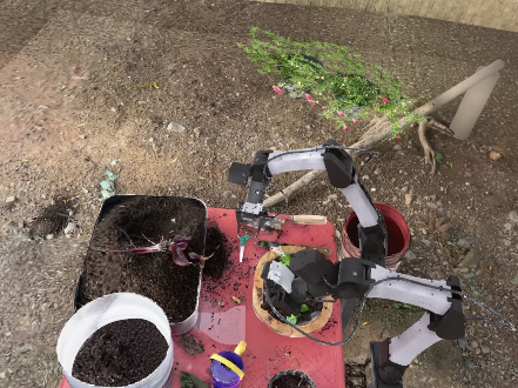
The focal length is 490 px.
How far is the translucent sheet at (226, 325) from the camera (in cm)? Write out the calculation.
Real size ~ 13.6 cm
Opposite edges: (199, 325), (245, 325)
Apparent size = 245 - 199 = 46 px
Distance = focal length * real size / apparent size = 490 * 13.6 / 46 = 144.9 cm
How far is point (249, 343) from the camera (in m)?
1.441
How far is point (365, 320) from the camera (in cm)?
230.7
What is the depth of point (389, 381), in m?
1.358
